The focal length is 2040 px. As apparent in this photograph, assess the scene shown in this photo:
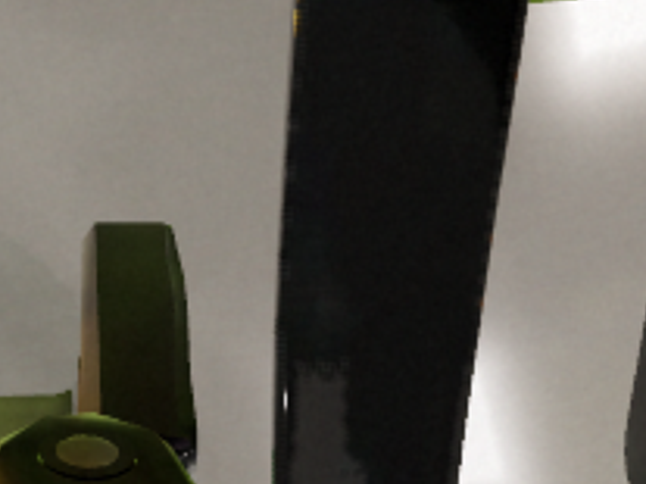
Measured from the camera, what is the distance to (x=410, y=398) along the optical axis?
0.19 m

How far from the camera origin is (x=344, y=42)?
0.17 metres

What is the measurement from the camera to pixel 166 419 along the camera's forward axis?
0.13 m

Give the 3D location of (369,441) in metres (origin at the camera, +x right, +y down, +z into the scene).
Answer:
(0.004, 0.018, 0.187)

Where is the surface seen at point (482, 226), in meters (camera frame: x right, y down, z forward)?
(0.014, -0.001, 0.182)

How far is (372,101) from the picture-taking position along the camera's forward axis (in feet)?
0.58

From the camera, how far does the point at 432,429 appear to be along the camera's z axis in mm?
187

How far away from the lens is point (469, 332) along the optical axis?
18.5 centimetres

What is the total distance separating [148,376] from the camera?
0.447ft

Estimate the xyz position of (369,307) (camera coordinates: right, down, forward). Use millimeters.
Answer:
(4, 6, 184)

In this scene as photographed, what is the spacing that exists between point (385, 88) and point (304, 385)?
0.03 meters

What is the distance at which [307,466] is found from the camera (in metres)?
0.18

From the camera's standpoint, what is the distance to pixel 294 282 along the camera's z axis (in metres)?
0.18
